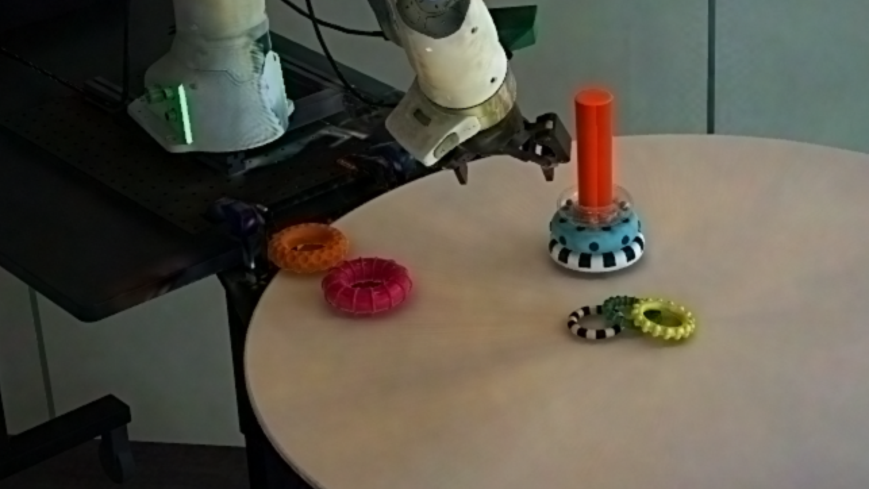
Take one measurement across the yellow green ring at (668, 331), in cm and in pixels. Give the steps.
Physical span ≈ 6.7 cm
Edges: (631, 311), (694, 326)
Span in the image = sqrt((694 - 631)^2 + (326 - 311)^2) = 65 px
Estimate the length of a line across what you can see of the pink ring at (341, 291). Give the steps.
Physical span ≈ 9.7 cm
Edges: (321, 285), (412, 285)
Span in the image = 412 - 321 = 91 px
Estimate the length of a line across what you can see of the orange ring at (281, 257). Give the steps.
Physical span ≈ 8.9 cm
Edges: (267, 247), (348, 247)
Span in the image = 348 - 267 = 81 px
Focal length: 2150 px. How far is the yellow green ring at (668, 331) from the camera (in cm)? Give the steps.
Distance from the camera = focal length * physical span / span in the image = 2150 * 6.7 / 65 = 221.6 cm
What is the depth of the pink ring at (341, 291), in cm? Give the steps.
Distance from the camera = focal length * physical span / span in the image = 2150 * 9.7 / 91 = 229.2 cm
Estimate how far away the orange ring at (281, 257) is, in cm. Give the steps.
Distance from the camera = focal length * physical span / span in the image = 2150 * 8.9 / 81 = 236.2 cm
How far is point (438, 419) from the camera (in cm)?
209.9
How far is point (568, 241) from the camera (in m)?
2.329
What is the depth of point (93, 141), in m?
2.761
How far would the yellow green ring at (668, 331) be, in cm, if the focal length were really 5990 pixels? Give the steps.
Distance from the camera = focal length * physical span / span in the image = 5990 * 6.7 / 65 = 617.4 cm
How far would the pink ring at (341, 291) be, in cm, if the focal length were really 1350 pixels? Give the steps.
Distance from the camera = focal length * physical span / span in the image = 1350 * 9.7 / 91 = 143.9 cm
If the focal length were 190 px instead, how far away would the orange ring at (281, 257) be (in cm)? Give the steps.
Distance from the camera = focal length * physical span / span in the image = 190 * 8.9 / 81 = 20.9 cm
